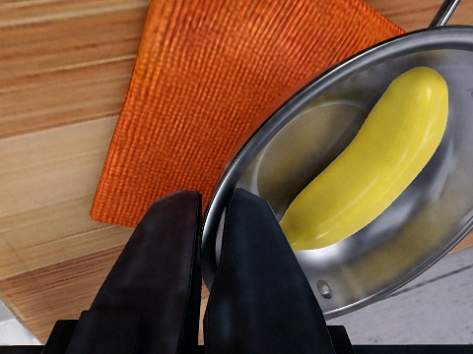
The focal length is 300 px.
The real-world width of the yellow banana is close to 21 mm.
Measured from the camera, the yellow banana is 84 mm away.
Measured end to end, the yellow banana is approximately 61 mm.
